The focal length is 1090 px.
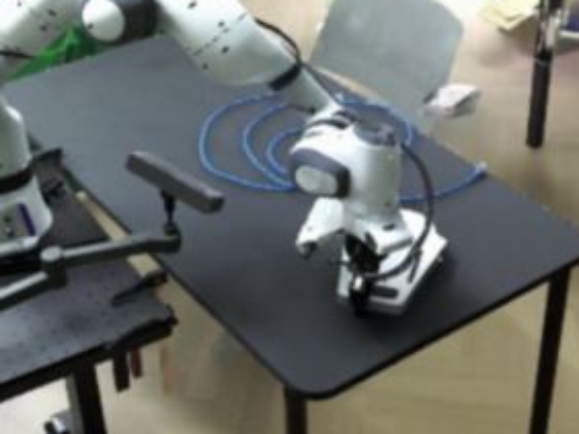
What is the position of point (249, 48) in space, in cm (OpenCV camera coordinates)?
(-6.1, -25.5, 164.9)

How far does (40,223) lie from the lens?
1994 millimetres

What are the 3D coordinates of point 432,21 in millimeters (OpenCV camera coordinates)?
(366, -500, 2785)

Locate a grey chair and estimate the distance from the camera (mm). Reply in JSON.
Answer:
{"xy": [370, 25], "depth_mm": 2925}

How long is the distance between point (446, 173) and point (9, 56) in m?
0.923

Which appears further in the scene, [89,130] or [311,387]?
[89,130]

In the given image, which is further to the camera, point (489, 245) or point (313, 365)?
point (489, 245)

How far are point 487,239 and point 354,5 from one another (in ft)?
3.578

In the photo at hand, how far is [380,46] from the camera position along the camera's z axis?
9.541 feet

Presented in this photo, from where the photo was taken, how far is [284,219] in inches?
84.27

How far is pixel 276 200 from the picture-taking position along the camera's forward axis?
219.4 cm

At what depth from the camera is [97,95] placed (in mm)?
2571

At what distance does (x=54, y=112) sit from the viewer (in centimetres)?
251.1

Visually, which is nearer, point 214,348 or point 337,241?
point 337,241

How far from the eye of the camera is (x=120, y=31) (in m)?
1.616

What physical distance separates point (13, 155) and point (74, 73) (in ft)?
2.641

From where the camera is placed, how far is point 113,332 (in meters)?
1.847

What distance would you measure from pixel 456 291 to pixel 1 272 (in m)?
0.820
